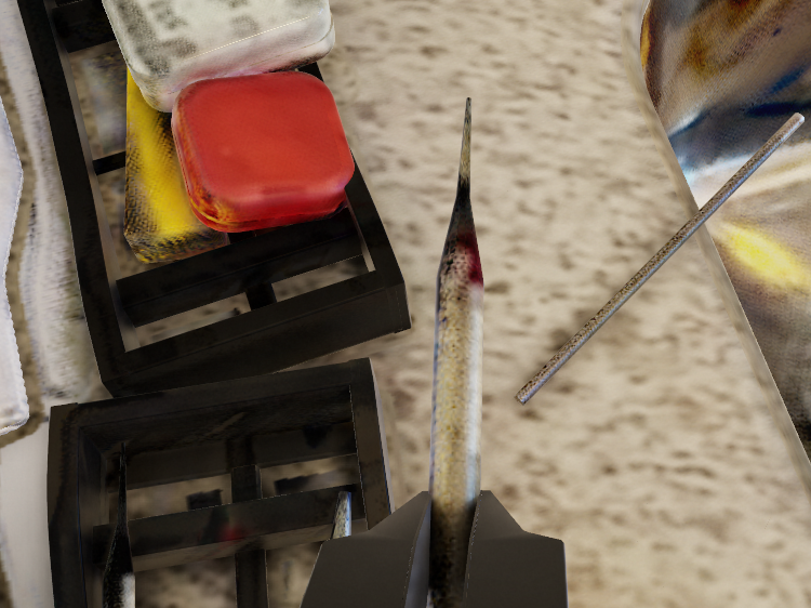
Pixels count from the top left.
[request] Is the small rounded container @ x=263, y=12 left or right of the robot hand?
[reply] Aligning the TCP with the small rounded container @ x=263, y=12 requires a shift to the left.
[request] Tell me how far the end effector's fingertips are from the black tray @ x=311, y=422.
[reply] The black tray @ x=311, y=422 is located 152 mm from the end effector's fingertips.
[request] fingertips to the thin rod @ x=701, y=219, forward component along the gripper's axis only?
[reply] Along the tool axis, the thin rod sits beyond the tool tip by 186 mm.
[request] pointing at the slender pointed instrument @ x=115, y=605: required horizontal and vertical move
[reply] You point straight at the slender pointed instrument @ x=115, y=605 after moving 90 mm left and 71 mm down.
[request] How much reach is still needed along the approach axis to get level with the small rounded container @ x=263, y=12?
[reply] To be level with the small rounded container @ x=263, y=12, the gripper must still advance 187 mm.
[request] Determine the axial distance between the fingertips and the small red case @ x=278, y=148.
[reply] The fingertips would draw level with the small red case @ x=278, y=148 after a forward move of 171 mm.
[request] What is the depth gap between the gripper fingertips and the slender pointed instrument @ x=115, y=605, along the approach direction only?
[reply] Along where the gripper points, the separation between its tips and the slender pointed instrument @ x=115, y=605 is 93 mm.
